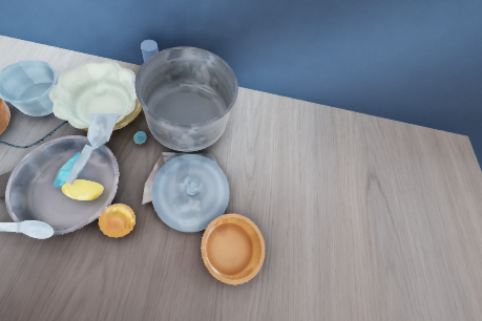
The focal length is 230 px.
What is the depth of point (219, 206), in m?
0.278
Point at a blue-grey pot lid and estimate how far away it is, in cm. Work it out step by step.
Location: (183, 196)
Endpoints: (151, 193), (228, 193)
Apparent size = 228 - 151 = 77 px
Physical size ≈ 9.4 cm
Depth = focal length · physical size / apparent size = 230 · 9.4 / 77 = 28.1 cm
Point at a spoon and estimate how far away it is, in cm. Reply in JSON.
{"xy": [43, 229], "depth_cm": 21.8}
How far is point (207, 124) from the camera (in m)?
0.247
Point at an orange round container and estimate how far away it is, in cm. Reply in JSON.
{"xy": [245, 243], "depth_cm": 26.7}
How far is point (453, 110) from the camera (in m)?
0.358
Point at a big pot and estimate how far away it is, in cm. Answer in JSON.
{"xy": [207, 86], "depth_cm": 34.7}
